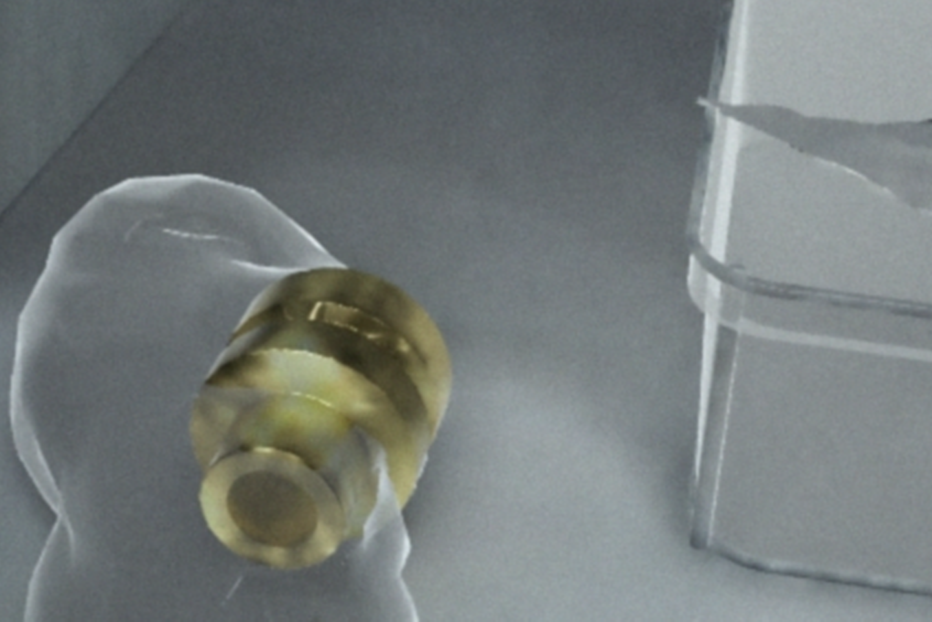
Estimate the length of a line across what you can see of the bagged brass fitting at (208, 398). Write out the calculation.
Physical span ≈ 4.8 cm
Edge pixels: (11, 398), (448, 398)
Span in pixels = 448 - 11 = 437 px
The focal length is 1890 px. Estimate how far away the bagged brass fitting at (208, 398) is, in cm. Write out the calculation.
Distance = focal length * physical span / span in pixels = 1890 * 4.8 / 437 = 20.8 cm
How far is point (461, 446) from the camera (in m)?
0.232
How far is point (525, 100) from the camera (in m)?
0.316
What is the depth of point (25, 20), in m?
0.271
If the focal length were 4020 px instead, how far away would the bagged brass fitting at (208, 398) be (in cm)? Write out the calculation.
Distance = focal length * physical span / span in pixels = 4020 * 4.8 / 437 = 44.2 cm
